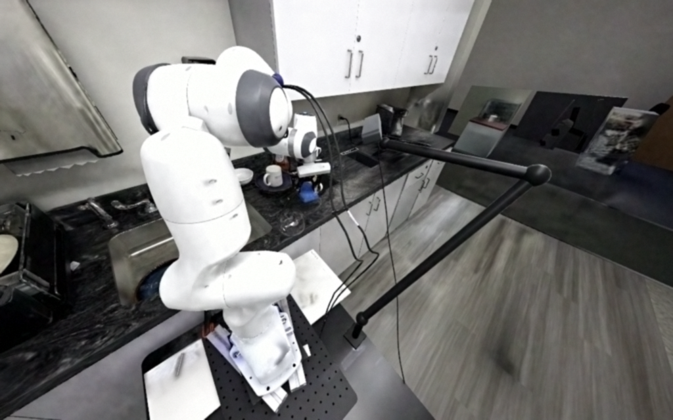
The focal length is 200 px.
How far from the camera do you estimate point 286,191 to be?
43.97 inches

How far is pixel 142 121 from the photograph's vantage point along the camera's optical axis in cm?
26.6

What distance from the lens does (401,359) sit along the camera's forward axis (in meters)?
1.278

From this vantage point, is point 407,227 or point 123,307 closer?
point 123,307

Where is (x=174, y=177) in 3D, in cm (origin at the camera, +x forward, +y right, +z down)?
(23.3, -19.1, -3.8)

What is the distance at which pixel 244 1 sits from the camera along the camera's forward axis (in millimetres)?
724

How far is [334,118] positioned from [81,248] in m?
1.488

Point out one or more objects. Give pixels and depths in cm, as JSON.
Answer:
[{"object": "black dish rack", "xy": [54, 252], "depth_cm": 64.5}, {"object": "wall cupboard door", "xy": [412, 65], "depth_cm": 131.8}, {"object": "base cabinet door", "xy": [399, 214], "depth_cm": 188.1}]

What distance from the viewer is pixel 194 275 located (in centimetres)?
32.2

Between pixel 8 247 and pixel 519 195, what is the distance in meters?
1.187

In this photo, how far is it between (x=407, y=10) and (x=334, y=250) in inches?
54.79

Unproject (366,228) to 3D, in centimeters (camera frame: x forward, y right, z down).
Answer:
(147.7, 22.3, 14.0)

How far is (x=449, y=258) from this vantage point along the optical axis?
6.365ft

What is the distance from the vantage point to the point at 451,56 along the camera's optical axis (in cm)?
163.0

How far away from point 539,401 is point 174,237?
2.025 meters

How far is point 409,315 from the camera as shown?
149.2 centimetres

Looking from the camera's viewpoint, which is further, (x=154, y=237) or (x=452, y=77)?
(x=452, y=77)

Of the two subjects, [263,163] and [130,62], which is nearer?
[130,62]
